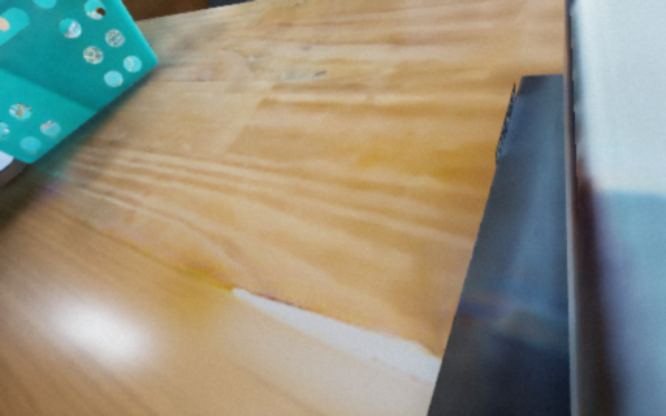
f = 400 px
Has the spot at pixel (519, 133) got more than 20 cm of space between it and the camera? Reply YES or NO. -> NO
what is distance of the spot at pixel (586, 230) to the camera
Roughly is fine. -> about 6 cm
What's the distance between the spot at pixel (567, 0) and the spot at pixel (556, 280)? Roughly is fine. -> about 7 cm
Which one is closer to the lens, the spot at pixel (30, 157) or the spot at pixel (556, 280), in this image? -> the spot at pixel (556, 280)
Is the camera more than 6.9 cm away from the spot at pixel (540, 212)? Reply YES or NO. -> YES
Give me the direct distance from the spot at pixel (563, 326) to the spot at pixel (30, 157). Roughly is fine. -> about 45 cm
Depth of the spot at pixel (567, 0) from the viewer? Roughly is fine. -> about 10 cm
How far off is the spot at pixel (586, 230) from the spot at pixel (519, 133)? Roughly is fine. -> about 7 cm
